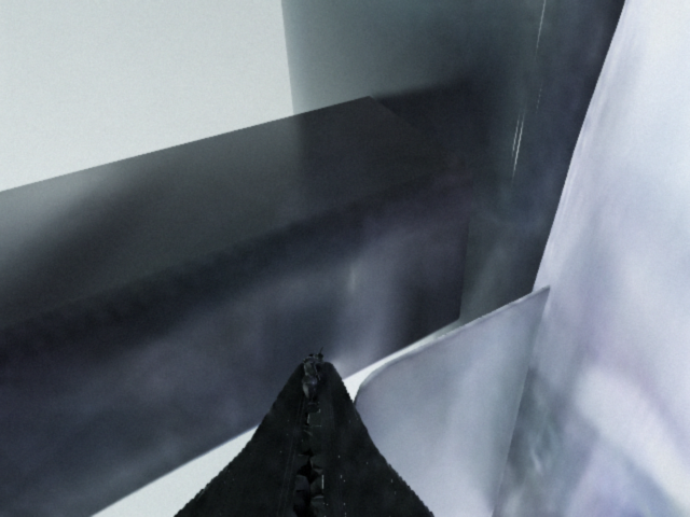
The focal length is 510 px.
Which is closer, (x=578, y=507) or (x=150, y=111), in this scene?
(x=578, y=507)

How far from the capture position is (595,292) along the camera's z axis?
0.085 metres

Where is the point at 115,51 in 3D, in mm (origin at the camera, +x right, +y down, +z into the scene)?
(-424, -384, 937)

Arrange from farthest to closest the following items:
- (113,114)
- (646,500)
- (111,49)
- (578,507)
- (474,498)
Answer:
1. (113,114)
2. (111,49)
3. (474,498)
4. (578,507)
5. (646,500)

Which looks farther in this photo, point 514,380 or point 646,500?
point 514,380

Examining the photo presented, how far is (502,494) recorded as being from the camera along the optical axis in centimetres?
14.0

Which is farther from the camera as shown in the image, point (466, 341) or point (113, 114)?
point (113, 114)

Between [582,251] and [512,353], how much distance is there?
0.031 m

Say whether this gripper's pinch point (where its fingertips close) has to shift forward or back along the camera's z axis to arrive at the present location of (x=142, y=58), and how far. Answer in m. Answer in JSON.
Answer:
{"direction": "forward", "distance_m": 0.849}

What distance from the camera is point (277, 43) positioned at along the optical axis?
96.5cm

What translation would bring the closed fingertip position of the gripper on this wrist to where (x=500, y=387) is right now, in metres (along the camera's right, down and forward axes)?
(0.041, 0.004, 0.014)

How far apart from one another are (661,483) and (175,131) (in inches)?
42.84

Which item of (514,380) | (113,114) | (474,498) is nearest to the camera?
(514,380)

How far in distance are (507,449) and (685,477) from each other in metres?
0.074

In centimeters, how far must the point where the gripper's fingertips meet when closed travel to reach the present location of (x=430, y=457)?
3.4

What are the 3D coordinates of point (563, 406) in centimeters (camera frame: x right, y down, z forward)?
(4.2, 2.9, 9.8)

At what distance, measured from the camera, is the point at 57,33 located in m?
0.908

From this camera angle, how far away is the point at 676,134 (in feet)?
0.217

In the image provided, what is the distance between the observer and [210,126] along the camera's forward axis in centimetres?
104.4

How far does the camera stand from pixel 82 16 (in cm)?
89.7

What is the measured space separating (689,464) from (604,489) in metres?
0.025

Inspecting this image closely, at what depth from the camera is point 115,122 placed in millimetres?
1014

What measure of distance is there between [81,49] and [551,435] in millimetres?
1063

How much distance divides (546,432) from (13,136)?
117.2 centimetres

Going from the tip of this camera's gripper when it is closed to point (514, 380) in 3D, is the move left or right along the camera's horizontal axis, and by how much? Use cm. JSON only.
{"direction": "right", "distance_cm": 4.5}

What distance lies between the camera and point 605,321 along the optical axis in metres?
0.082

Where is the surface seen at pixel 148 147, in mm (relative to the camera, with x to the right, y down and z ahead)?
(-409, -232, 1052)
